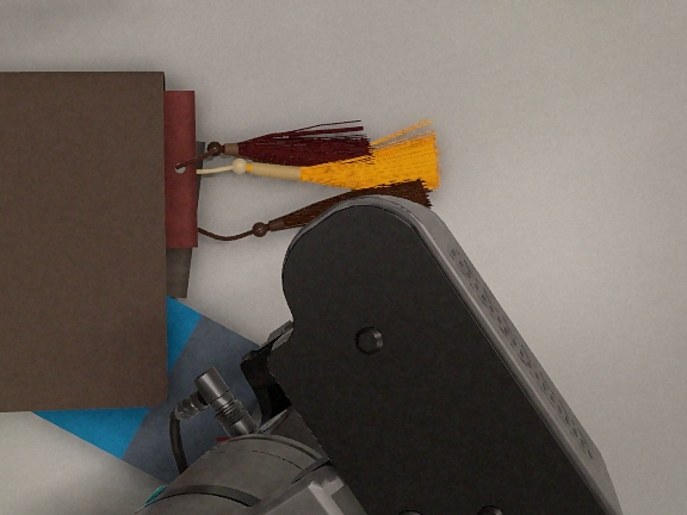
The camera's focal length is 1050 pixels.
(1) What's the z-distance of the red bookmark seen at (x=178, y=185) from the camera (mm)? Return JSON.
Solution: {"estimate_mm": 465}
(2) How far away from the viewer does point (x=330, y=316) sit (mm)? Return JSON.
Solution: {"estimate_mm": 219}
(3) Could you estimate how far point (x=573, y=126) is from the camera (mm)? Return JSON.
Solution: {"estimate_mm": 496}
